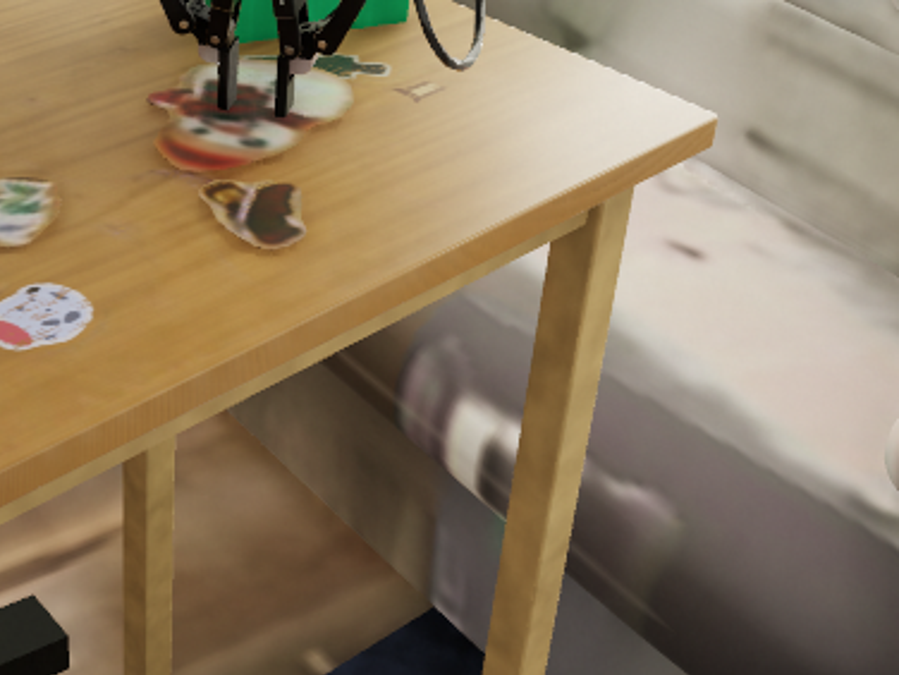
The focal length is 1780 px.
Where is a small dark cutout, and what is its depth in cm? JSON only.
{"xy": [233, 204], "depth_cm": 92.6}
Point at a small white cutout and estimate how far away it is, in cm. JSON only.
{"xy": [20, 209], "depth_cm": 91.1}
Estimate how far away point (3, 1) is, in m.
1.13
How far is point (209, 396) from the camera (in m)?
0.82
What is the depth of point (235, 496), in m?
2.25
